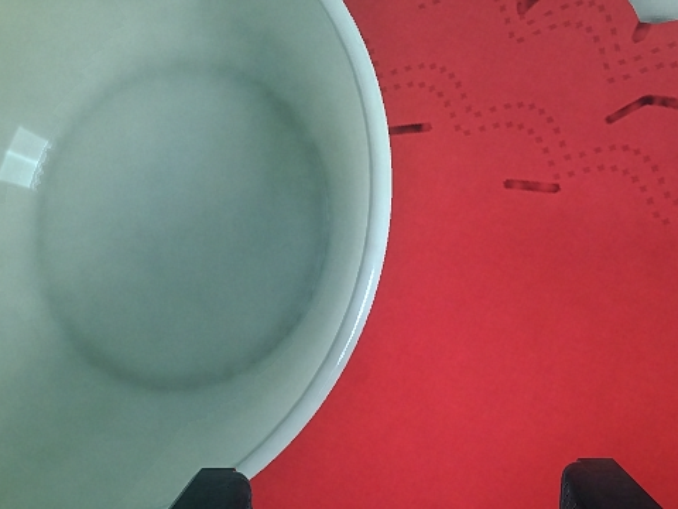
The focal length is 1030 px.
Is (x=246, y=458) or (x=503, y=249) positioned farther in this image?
(x=503, y=249)

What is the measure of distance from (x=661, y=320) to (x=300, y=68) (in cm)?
9.3

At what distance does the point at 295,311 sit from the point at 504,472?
2.25 inches

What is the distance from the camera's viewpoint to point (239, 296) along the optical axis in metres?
0.235

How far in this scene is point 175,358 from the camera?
0.780 feet

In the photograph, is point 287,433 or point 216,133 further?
point 216,133

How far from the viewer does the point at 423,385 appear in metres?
0.227

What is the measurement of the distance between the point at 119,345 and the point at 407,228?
73 mm

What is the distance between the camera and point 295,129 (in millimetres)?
233

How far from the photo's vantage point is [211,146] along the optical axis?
0.240 m

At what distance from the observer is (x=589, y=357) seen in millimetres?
217

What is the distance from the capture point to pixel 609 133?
21.9cm

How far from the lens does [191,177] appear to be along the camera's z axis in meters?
0.242

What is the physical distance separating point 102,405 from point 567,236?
0.360ft

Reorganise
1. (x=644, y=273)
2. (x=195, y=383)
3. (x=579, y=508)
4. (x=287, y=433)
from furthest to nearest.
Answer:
1. (x=195, y=383)
2. (x=644, y=273)
3. (x=287, y=433)
4. (x=579, y=508)

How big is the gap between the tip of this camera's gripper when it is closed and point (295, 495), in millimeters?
118

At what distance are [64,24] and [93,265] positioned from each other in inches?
2.20

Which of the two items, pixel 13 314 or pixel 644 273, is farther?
pixel 13 314

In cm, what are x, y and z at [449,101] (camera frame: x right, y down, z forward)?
(2.5, -3.4, 23.1)

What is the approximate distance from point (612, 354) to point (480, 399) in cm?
3.0

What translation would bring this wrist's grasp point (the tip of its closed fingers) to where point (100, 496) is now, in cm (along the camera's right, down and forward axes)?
(-5.4, 1.4, 7.9)

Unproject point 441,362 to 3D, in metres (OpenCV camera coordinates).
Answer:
(0.022, 0.024, 0.226)

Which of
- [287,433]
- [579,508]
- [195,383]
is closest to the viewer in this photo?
[579,508]

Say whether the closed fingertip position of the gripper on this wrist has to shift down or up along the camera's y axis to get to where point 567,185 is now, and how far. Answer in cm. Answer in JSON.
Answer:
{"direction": "up", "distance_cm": 4.8}

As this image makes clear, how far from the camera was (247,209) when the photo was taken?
0.236m

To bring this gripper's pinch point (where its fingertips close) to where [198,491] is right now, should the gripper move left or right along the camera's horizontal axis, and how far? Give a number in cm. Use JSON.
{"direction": "left", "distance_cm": 2.3}

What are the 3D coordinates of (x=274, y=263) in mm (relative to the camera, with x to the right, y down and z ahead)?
(-14, 2, 232)
